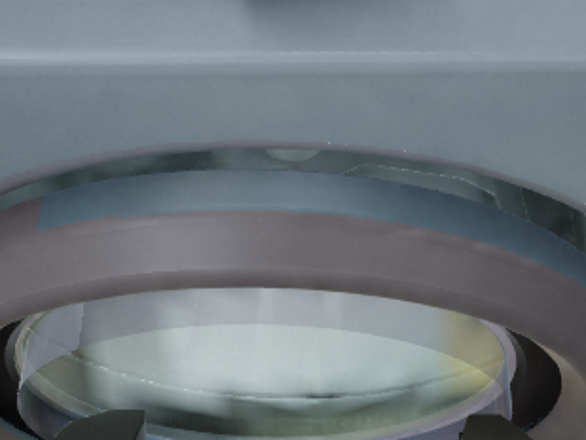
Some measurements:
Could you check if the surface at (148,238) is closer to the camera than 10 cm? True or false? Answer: false
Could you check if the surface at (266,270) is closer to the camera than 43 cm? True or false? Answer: true
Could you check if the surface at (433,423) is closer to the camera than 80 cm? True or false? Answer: true
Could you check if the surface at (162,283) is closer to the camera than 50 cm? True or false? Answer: true
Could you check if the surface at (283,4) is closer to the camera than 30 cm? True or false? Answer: true
